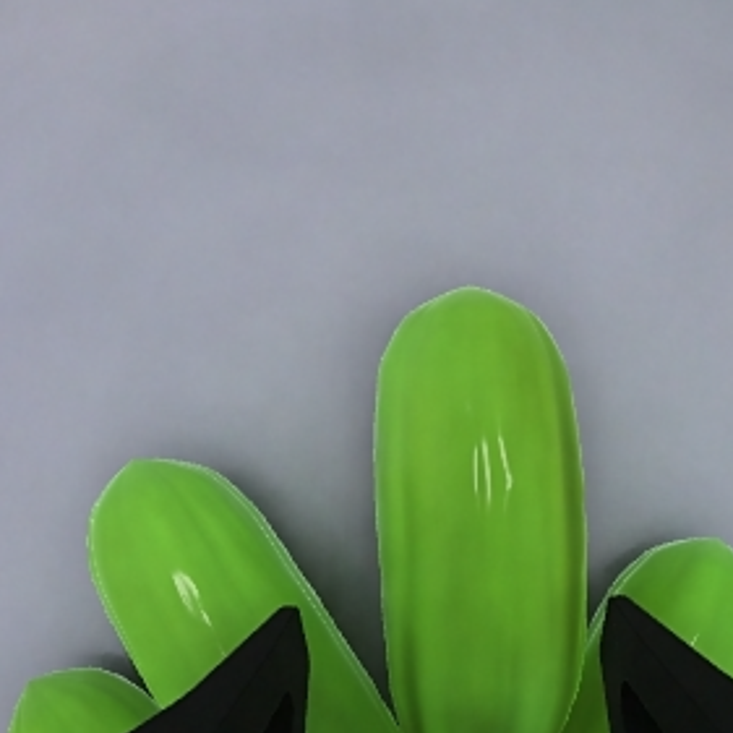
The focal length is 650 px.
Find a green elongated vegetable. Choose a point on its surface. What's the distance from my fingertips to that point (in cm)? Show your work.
Where the fingertips would meet: at (454, 630), depth ≈ 10.8 cm
Green elongated vegetable: at (499, 382), depth ≈ 12.9 cm
Ahead = object depth − fingertip depth = 12.9 − 10.8 = 2.1 cm
Right of the fingertips ≈ 1.0 cm
Down from the fingertips ≈ -4.4 cm
Distance = √(ahead² + right² + down²) = √(2.1² + 1.0² + (-4.4)²) = 5.0 cm
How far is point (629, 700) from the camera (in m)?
0.094
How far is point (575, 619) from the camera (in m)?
0.132
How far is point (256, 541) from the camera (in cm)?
13.4
